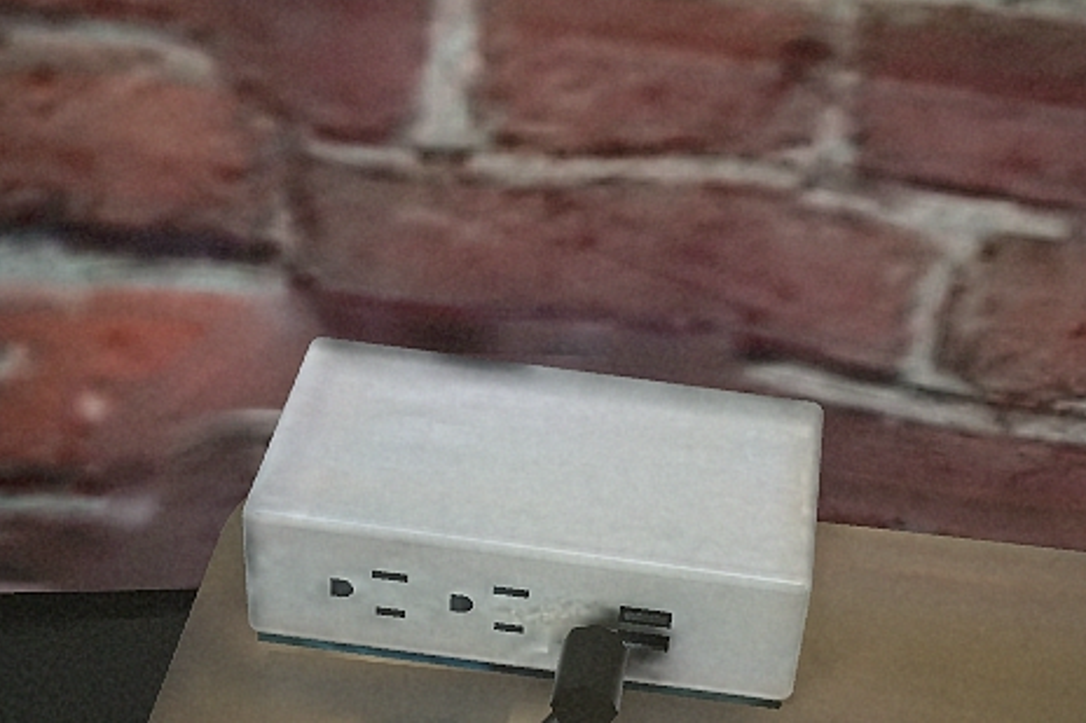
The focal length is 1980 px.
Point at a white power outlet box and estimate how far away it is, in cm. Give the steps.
Position in the image: (523, 511)
Endpoints: (252, 484), (814, 557)
Size in the image = sqrt((814 - 252)**2 + (557 - 484)**2) = 567 px
Physical size ~ 13.9 cm
Depth = focal length * physical size / size in the image = 1980 * 13.9 / 567 = 48.5 cm
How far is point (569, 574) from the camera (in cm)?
48.3
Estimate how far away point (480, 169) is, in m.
0.508
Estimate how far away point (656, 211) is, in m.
0.525
